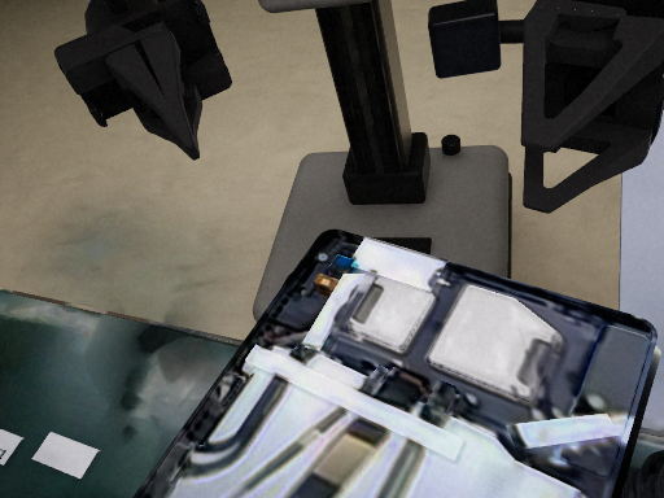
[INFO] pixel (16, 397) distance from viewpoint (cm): 41
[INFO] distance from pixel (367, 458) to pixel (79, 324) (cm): 31
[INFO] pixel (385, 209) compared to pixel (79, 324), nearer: pixel (79, 324)
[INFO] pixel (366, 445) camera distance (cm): 22
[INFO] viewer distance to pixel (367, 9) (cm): 88
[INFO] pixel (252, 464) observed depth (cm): 22
